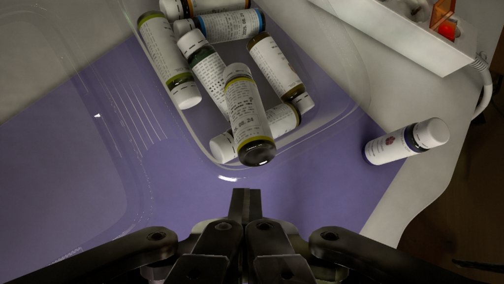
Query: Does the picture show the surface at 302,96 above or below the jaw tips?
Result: The surface at 302,96 appears above the jaw tips in the picture.
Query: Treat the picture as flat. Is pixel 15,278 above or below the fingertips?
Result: In the picture, pixel 15,278 is below the fingertips.
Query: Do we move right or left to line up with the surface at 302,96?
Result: Right.
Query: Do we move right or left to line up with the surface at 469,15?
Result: Right.
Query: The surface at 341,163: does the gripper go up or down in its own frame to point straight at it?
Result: You'd move down.
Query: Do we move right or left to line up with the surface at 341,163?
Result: Right.
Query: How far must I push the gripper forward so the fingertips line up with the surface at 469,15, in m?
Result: The surface at 469,15 is 0.296 m ahead.
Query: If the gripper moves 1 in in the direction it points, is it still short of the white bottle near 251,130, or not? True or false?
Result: true
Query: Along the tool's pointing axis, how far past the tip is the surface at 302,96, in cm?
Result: 13.4 cm forward.
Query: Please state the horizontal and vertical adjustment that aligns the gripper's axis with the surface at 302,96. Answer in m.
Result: Go 0.045 m right and 0.044 m up.
